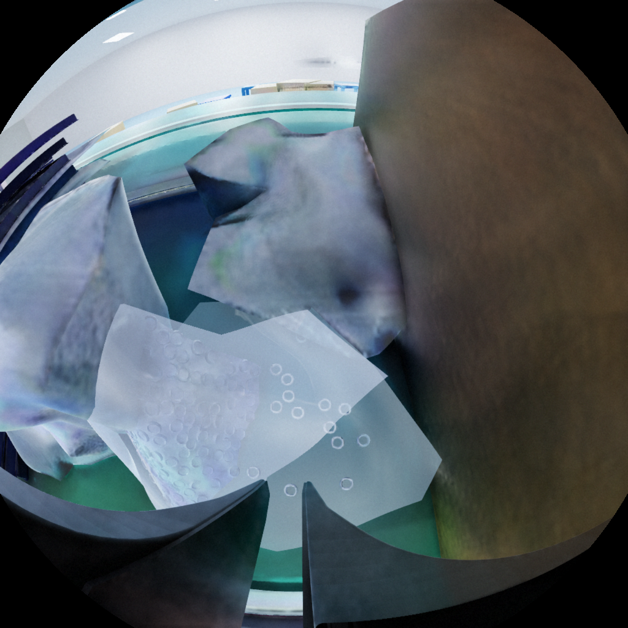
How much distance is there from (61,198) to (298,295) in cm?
15.7

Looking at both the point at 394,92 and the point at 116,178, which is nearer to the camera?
the point at 116,178

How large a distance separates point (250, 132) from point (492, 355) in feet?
0.727

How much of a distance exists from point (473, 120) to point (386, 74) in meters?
0.112

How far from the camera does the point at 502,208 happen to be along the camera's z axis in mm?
61

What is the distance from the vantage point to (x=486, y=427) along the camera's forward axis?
0.243ft

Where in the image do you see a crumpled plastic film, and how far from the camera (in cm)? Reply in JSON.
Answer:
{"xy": [260, 197], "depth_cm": 17.9}

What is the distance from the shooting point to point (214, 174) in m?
0.162

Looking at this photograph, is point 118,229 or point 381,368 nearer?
point 118,229

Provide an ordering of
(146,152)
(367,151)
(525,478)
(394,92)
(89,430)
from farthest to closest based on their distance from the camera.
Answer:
1. (146,152)
2. (367,151)
3. (394,92)
4. (89,430)
5. (525,478)

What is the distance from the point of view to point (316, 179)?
152 millimetres

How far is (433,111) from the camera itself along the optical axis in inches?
3.24

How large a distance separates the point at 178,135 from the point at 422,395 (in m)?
0.701

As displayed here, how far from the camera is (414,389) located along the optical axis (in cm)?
13.8

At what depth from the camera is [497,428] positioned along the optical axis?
0.222 ft

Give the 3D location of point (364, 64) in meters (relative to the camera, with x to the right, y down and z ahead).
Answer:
(0.047, -0.231, 0.144)

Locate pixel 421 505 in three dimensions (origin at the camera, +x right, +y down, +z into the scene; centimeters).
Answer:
(6.4, 11.4, 10.9)

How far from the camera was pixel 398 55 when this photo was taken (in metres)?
0.090
